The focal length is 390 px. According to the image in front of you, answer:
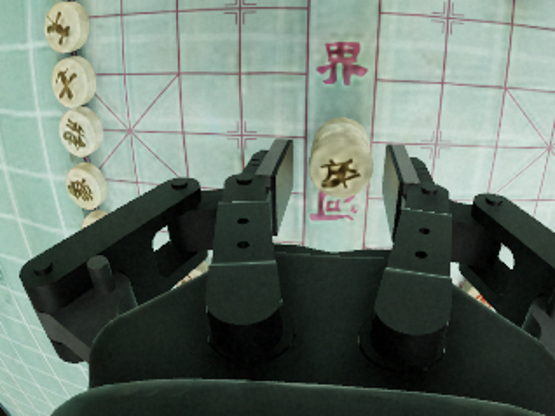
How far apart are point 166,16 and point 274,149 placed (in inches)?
3.33

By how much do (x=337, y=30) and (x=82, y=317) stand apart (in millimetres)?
140

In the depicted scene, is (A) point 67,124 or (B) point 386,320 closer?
(B) point 386,320

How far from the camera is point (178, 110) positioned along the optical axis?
7.16 inches

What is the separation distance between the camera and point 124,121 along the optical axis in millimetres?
190

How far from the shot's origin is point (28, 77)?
0.190 meters

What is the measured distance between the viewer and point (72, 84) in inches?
6.80

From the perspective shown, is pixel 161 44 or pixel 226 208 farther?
pixel 161 44

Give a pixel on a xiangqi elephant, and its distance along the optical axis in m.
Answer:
(63, 30), 0.160 m

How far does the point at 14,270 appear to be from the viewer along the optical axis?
274mm

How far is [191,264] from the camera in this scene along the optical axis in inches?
4.56

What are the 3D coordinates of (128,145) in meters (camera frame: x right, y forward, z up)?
(-0.079, 0.196, 0.030)

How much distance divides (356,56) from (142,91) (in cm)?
10.4

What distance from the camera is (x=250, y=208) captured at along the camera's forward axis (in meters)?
0.091

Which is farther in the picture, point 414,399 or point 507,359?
point 507,359

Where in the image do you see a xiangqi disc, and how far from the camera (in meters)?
[89, 186], 0.199 meters

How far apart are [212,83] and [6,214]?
0.196 meters

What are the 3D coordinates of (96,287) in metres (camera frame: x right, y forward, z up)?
(-0.040, 0.082, -0.019)

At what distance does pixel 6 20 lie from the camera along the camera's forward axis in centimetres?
17.5
